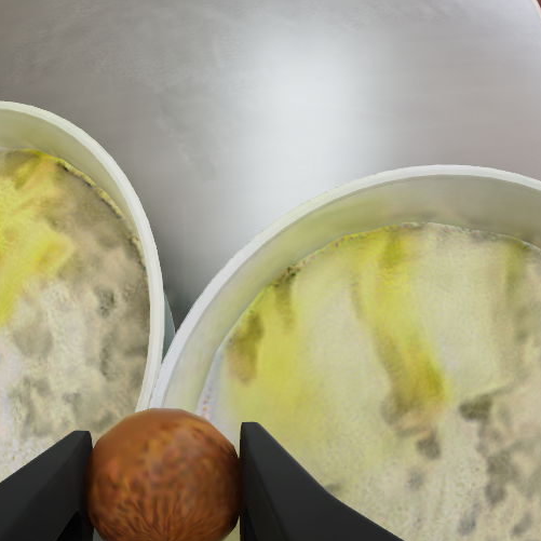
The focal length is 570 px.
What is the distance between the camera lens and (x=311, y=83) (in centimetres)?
23.9

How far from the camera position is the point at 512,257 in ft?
0.54

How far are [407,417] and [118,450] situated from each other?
0.309 feet

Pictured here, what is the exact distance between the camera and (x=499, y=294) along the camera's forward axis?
0.16 metres

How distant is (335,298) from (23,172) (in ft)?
0.38

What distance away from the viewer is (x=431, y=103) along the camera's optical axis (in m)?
0.23

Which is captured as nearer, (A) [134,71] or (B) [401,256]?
(B) [401,256]

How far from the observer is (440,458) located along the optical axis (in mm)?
152

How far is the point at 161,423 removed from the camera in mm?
86

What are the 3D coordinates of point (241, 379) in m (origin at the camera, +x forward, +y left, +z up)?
(0.157, 0.008, -0.031)

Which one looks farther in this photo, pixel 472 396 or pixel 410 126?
pixel 410 126

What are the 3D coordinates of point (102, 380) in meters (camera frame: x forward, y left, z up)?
(0.161, 0.050, -0.033)

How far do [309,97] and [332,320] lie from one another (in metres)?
0.12

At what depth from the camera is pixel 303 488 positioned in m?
0.06

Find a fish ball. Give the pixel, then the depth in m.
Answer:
[161,489], 0.077 m

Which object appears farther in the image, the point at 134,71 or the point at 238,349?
the point at 134,71

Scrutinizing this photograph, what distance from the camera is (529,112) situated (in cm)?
22.8

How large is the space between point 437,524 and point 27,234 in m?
0.16
